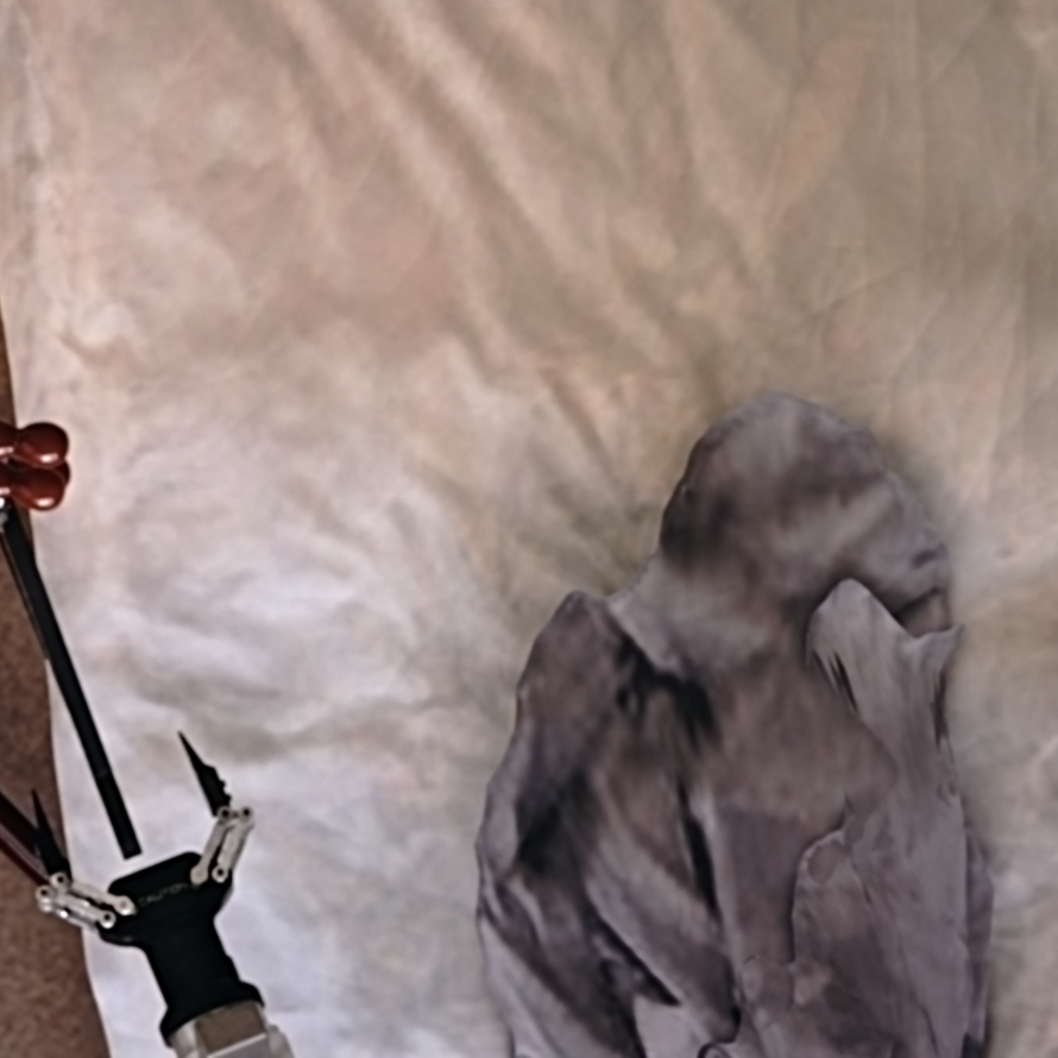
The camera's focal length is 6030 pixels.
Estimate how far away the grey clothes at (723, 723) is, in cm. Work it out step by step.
Physical span ≈ 33.2 cm
Opposite edges: (515, 723), (947, 723)
Span in the image = 947 − 515 = 432 px
Distance from the camera = focal length × physical span ÷ span in the image = 6030 × 33.2 ÷ 432 = 463.4 cm
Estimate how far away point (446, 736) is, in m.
4.56
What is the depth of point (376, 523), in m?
4.57
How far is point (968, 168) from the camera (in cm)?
466.4
